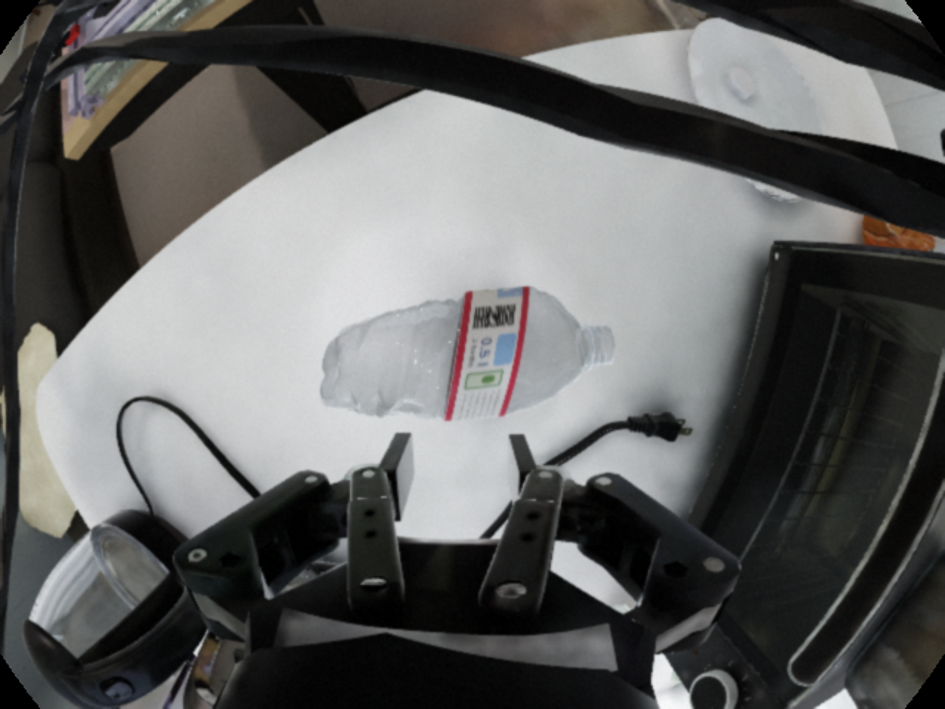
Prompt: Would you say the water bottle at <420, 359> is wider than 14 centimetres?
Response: no

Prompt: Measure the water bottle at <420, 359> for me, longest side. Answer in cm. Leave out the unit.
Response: 16.8

